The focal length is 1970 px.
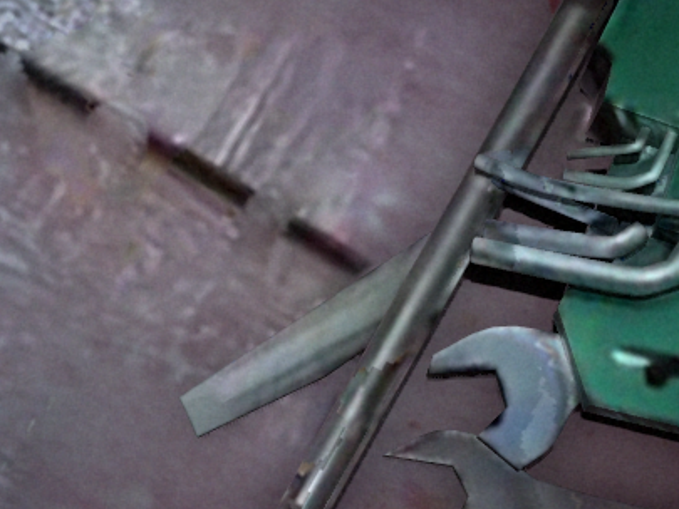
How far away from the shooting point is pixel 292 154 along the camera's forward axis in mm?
423

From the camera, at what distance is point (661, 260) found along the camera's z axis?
1.340 feet

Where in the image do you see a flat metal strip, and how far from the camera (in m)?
(299, 347), 0.413 m

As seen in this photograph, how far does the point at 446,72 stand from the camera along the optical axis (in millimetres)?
427

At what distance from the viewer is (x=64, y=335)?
0.415 m

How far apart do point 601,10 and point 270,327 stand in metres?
0.097

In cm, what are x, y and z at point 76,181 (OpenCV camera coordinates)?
(-5.6, -1.6, 42.0)

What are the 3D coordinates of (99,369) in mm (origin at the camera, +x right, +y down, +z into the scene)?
(-50, 24, 414)

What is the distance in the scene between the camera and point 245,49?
1.399ft

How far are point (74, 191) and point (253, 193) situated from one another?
0.038 metres

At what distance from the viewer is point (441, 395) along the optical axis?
415 millimetres

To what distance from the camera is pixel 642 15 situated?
407 millimetres

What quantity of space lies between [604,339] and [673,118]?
0.155 feet

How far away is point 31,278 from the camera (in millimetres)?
416

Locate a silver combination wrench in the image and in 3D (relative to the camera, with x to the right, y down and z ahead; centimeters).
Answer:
(510, 350), at (3.6, 2.0, 41.0)

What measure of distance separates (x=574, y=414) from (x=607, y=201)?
1.87 inches
